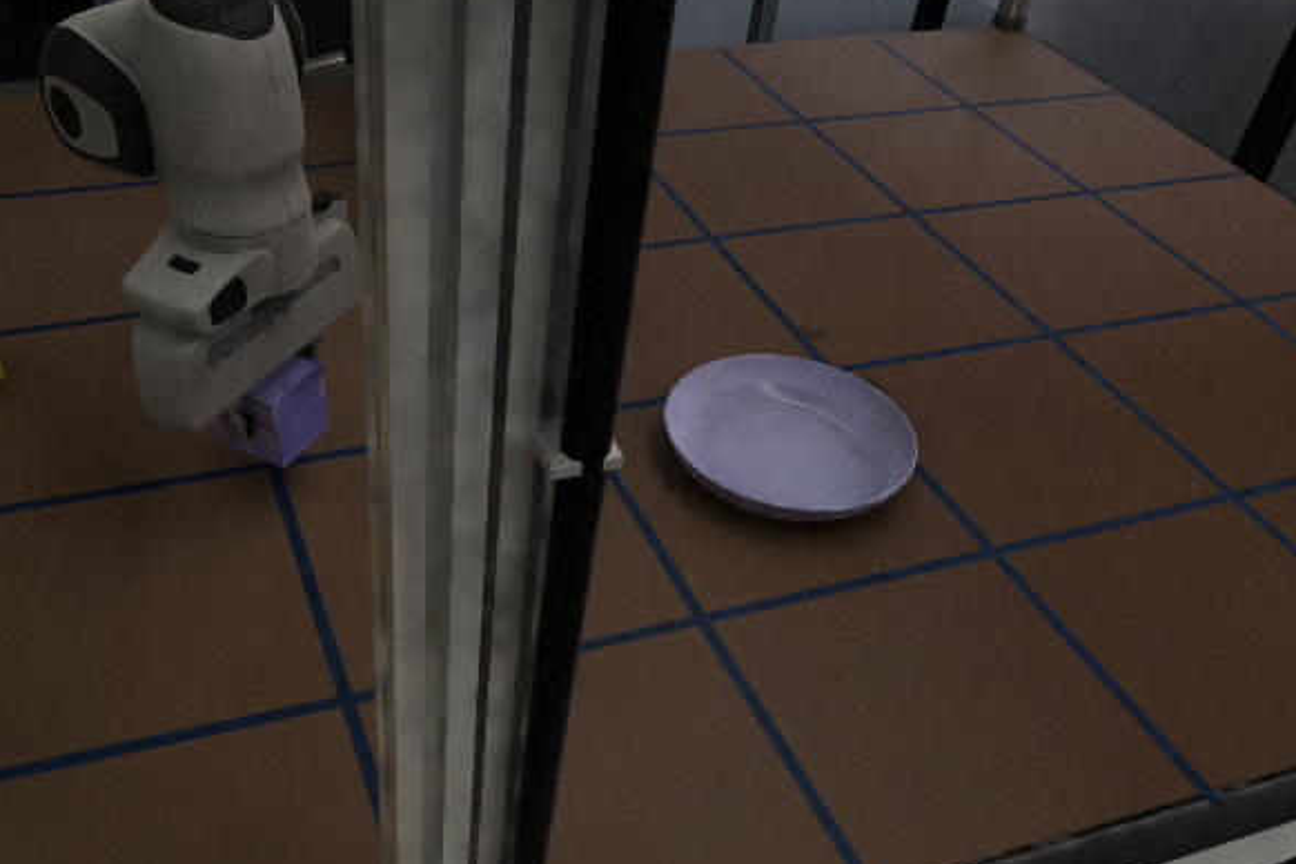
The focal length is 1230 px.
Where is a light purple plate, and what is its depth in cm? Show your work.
Pixel: (807, 421)
Edge pixels: (666, 407), (912, 469)
Span in the image = sqrt((912 - 666)^2 + (469 - 407)^2) = 254 px
Actual span ≈ 20.2 cm
Depth = focal length * actual span / span in the image = 1230 * 20.2 / 254 = 97.8 cm
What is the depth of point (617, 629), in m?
0.853
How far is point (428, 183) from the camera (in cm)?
28.6
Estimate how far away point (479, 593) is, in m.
0.387
